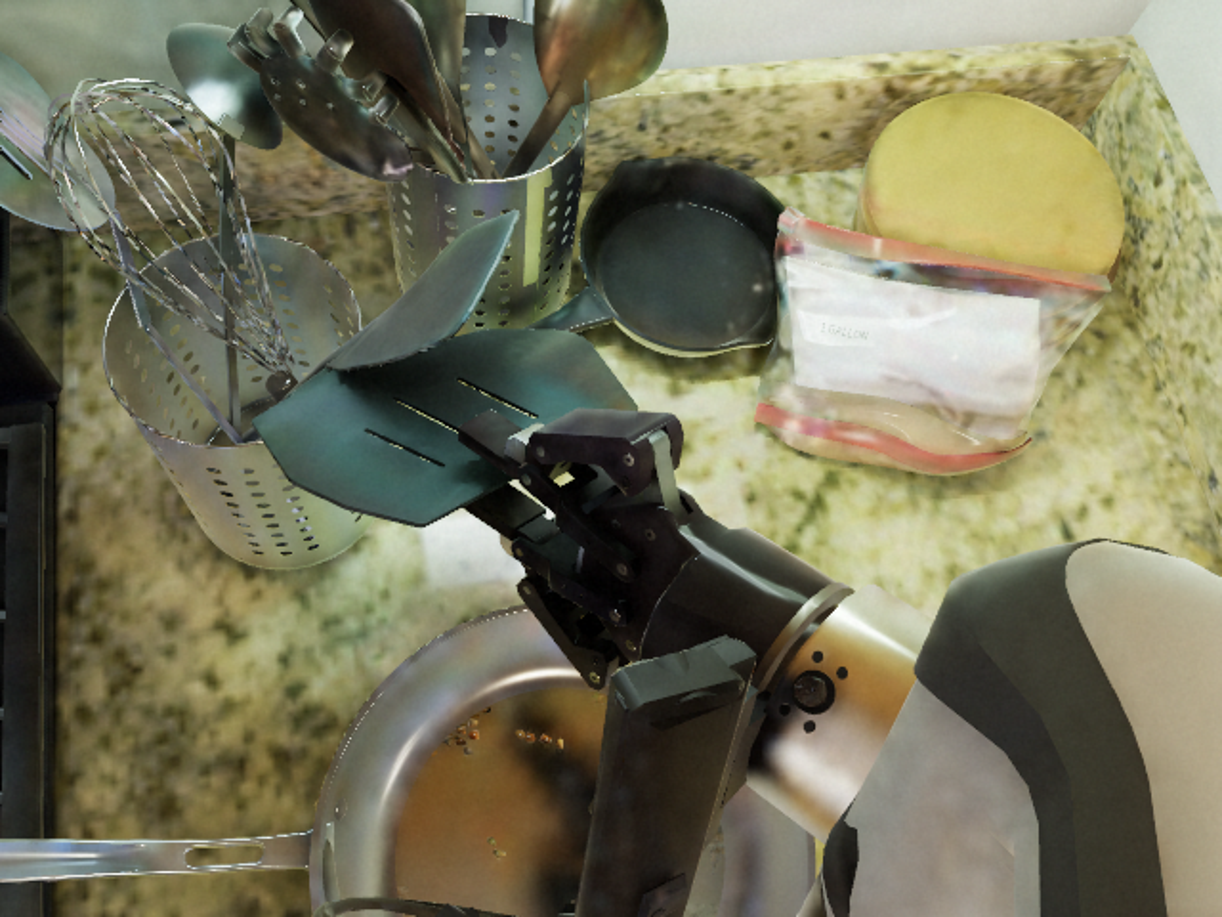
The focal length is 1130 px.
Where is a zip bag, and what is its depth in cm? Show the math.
Position in the image: (877, 394)
Opposite edges: (777, 325), (1046, 384)
Size in pixels = √((1046 − 777)² + (384 − 325)²) = 275 px
Real size ≈ 17.4 cm
Distance = focal length × real size / size in pixels = 1130 × 17.4 / 275 = 71.5 cm
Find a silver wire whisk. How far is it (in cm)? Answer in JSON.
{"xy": [281, 379], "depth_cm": 62.1}
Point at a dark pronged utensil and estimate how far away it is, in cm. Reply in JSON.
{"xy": [308, 81], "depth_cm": 53.1}
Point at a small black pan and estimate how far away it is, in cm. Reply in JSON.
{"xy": [701, 251], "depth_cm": 81.8}
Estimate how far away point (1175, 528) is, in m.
0.77
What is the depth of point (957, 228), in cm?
75.5
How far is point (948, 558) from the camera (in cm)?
74.6
